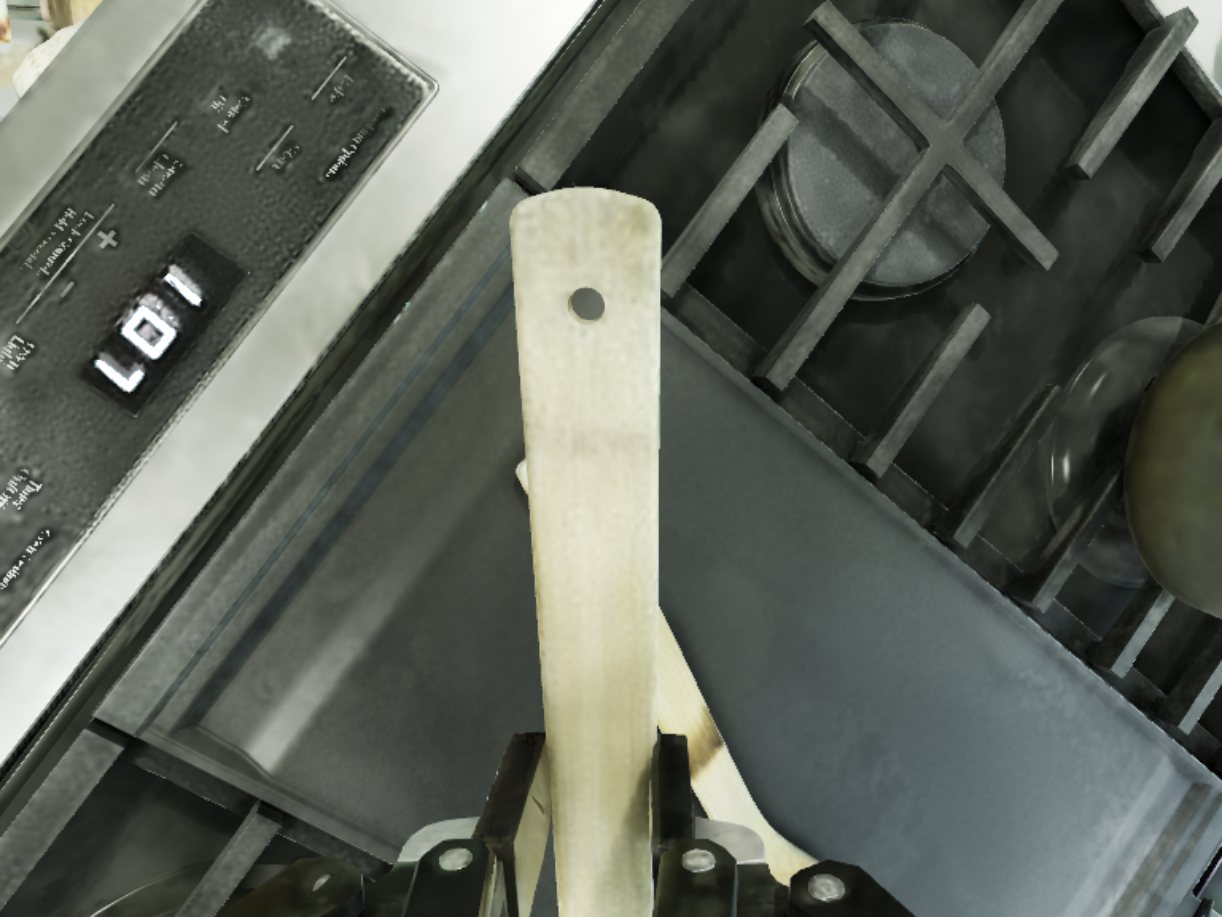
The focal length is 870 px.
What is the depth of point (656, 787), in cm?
15.4
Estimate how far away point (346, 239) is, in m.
0.31
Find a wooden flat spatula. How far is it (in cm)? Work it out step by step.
Location: (600, 384)
Endpoints: (533, 552), (658, 552)
Apparent size = 658 - 533 = 125 px
Real size: about 2.3 cm
Depth = focal length * real size / apparent size = 870 * 2.3 / 125 = 16.0 cm
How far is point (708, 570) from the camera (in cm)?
35.8
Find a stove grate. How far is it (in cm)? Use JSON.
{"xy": [1062, 553], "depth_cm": 41.1}
